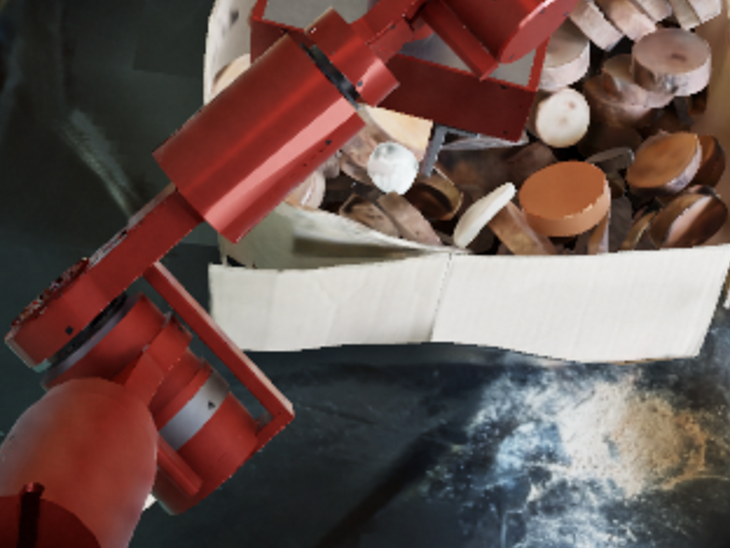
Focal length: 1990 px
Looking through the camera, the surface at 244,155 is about 95 centimeters away.
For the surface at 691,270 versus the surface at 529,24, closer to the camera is the surface at 529,24.
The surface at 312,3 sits 110 centimeters from the camera.
